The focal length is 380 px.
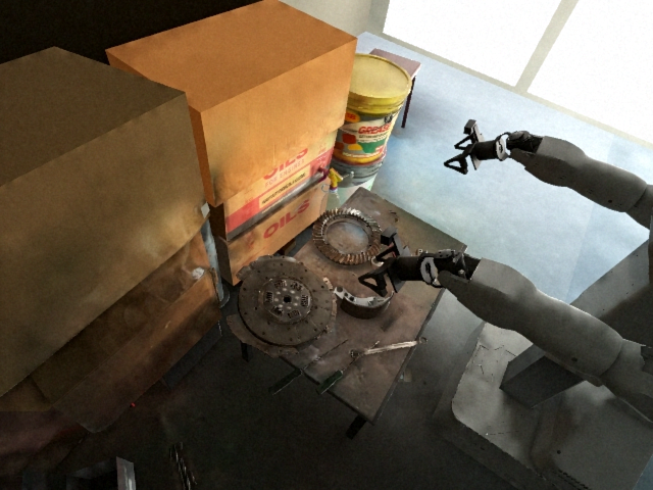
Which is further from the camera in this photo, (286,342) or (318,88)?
(318,88)

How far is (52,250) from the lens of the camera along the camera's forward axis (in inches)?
28.41

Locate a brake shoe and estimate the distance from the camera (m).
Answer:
(360, 308), 1.263 m

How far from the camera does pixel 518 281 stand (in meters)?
0.75

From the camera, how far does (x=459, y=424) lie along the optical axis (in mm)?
1258

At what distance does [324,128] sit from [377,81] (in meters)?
0.32

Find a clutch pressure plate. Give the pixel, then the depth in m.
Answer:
[242,330], 1.145 m

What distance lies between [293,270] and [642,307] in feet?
3.05

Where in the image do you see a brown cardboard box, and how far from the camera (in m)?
[88, 391], 0.917 m

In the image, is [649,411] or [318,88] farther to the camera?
[318,88]

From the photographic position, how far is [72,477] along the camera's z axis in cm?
111.7

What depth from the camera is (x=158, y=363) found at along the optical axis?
1.14m

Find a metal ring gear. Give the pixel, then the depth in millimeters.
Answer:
[340,255], 1420 millimeters

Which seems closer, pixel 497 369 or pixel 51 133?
pixel 51 133

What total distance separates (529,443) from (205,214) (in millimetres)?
1232

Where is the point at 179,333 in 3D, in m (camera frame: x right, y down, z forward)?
(-0.443, 0.265, 1.149)

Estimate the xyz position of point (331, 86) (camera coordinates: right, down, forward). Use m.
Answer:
(0.016, -0.555, 1.338)

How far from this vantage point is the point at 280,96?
1149 millimetres

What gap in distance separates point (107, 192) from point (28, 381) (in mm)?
462

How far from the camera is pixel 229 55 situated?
3.708 ft

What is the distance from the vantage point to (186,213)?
100.2 centimetres
